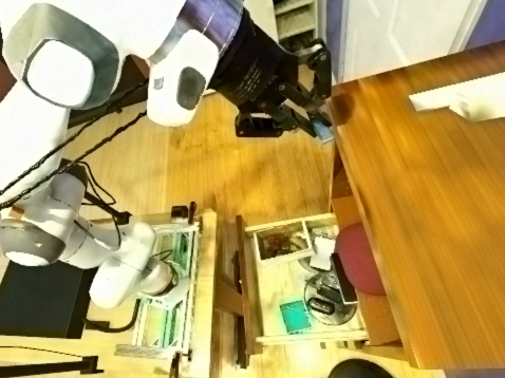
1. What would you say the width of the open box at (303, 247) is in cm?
9.8 cm.
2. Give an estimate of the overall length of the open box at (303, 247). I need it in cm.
14.6 cm.
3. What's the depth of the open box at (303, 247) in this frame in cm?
81.2 cm.
